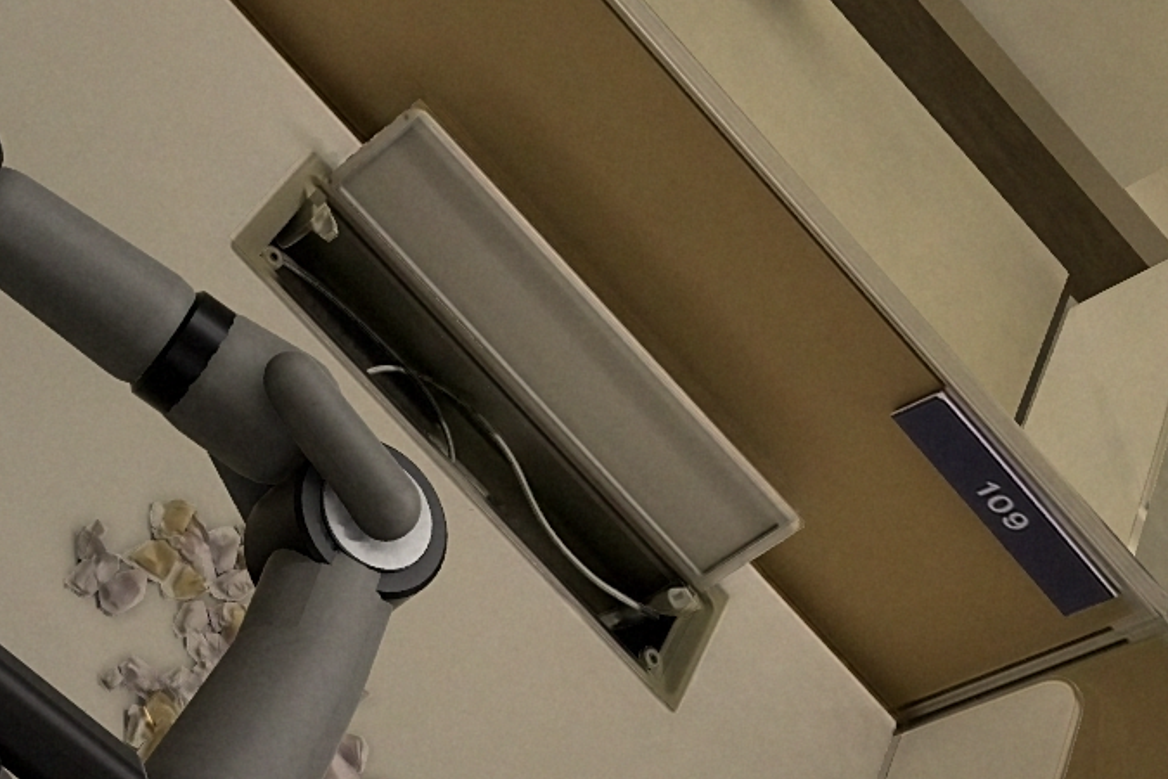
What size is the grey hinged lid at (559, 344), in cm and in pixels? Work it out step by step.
Real size ≈ 46.1 cm
Endpoints: (370, 139), (756, 557)
Size in pixels = √((756 − 370)² + (557 − 139)²) = 569 px
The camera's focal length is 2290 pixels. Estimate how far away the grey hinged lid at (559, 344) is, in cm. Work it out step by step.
Distance from the camera = focal length × real size / size in pixels = 2290 × 46.1 / 569 = 185.5 cm
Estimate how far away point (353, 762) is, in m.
1.56
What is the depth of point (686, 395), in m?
1.81
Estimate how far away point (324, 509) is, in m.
1.12
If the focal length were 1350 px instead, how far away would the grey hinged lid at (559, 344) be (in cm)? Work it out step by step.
Distance from the camera = focal length × real size / size in pixels = 1350 × 46.1 / 569 = 109.4 cm
